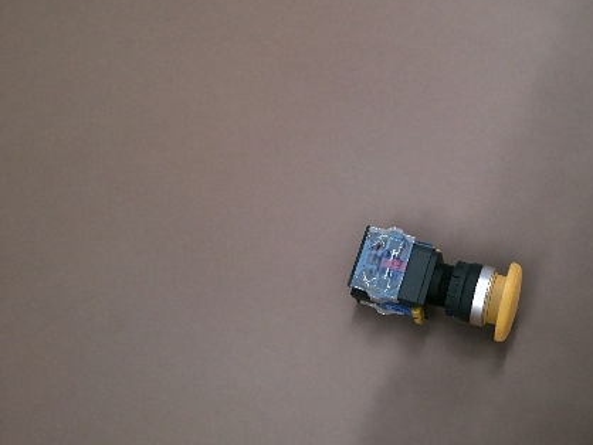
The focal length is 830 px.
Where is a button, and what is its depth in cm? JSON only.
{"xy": [397, 274], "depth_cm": 39.9}
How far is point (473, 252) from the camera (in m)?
0.432
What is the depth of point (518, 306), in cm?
41.8
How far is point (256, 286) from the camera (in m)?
0.435
